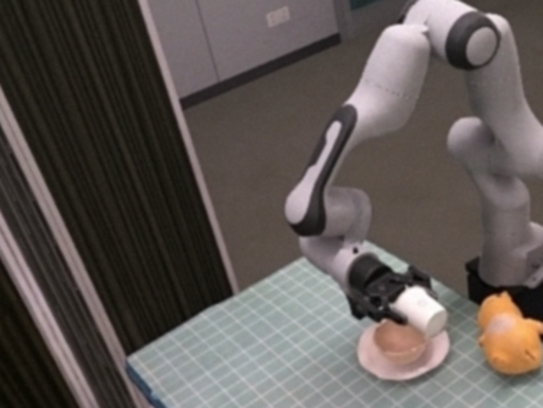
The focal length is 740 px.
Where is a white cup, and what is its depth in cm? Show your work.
Location: (428, 315)
Opposite edges: (402, 292), (442, 332)
Apparent size = sqrt((442 - 402)^2 + (332 - 292)^2) = 57 px
Real size ≈ 9.8 cm
Depth = focal length * real size / apparent size = 740 * 9.8 / 57 = 127.2 cm
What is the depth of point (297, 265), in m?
1.975
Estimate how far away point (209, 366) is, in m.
1.705
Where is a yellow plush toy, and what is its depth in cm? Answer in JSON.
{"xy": [519, 343], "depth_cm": 149.1}
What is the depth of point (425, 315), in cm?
127.1
